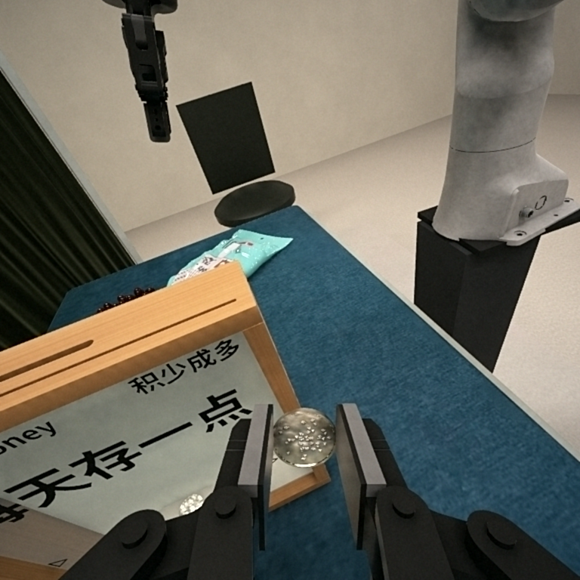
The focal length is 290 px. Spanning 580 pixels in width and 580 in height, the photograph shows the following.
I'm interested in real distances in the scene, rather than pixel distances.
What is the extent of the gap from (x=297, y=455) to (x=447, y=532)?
59 mm

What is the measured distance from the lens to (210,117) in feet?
4.889

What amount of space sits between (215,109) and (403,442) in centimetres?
168.1

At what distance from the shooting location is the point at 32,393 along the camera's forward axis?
121 millimetres

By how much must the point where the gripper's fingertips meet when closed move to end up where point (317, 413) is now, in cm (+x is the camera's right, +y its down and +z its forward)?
(0.5, -0.7, 0.4)

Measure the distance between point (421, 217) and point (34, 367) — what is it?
61.6 cm

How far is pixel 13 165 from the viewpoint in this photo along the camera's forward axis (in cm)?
69.5

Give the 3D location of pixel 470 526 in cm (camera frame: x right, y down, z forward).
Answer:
(3.9, 5.2, 6.3)

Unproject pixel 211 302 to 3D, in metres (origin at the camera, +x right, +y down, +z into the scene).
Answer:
(-0.038, 0.006, 0.140)

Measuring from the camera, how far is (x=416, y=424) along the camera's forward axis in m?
0.294

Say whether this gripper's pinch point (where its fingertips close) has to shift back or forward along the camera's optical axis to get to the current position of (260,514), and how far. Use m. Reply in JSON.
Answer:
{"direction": "back", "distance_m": 0.030}

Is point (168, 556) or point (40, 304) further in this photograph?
point (40, 304)

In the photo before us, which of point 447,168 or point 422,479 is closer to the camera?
point 422,479

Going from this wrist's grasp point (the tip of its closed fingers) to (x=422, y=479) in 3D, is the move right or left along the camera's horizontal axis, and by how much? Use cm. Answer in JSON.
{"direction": "right", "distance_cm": 11.3}

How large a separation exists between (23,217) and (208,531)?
968 millimetres

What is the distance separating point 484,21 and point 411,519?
0.545 metres

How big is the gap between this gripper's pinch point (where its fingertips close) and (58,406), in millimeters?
108

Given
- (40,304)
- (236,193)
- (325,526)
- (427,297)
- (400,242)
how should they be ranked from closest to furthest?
1. (325,526)
2. (427,297)
3. (40,304)
4. (236,193)
5. (400,242)

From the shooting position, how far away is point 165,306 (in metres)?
0.146

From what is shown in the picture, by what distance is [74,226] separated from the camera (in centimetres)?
81.8

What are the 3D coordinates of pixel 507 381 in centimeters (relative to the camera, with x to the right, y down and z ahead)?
(77.9, 32.8, 103.1)

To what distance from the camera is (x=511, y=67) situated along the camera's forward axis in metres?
0.357

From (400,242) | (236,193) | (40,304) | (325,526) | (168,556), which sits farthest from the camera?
(400,242)

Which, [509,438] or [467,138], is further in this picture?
[467,138]

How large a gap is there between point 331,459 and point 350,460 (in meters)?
0.236

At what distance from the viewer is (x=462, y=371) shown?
1.068ft

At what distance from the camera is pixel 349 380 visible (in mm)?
350
